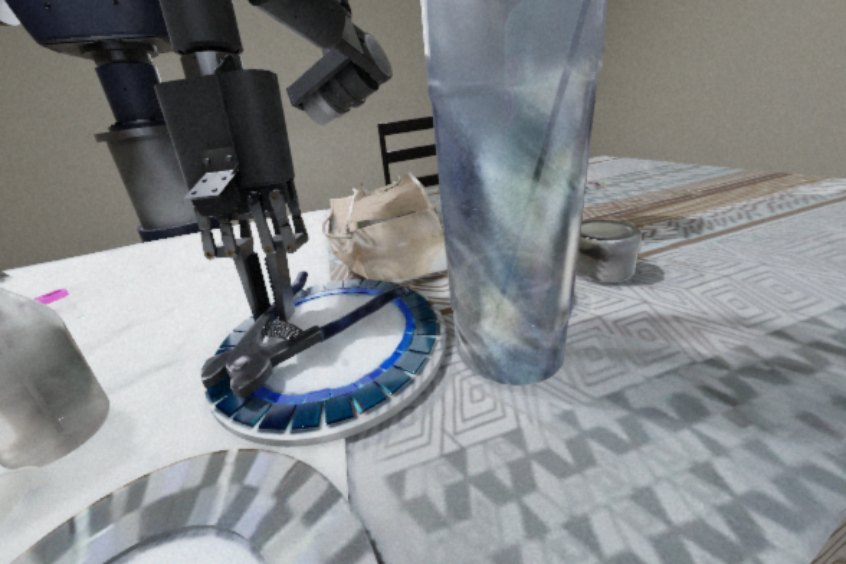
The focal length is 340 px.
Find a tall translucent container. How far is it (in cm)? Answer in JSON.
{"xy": [512, 16], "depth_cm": 14.5}
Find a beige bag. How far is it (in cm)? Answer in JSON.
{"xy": [407, 248], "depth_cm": 38.9}
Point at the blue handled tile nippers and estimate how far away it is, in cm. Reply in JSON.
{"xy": [251, 373], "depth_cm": 23.7}
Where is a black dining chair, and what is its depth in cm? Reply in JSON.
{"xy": [405, 127], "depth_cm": 128.5}
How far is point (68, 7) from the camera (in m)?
0.55
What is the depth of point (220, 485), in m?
0.18
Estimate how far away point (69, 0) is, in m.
0.55
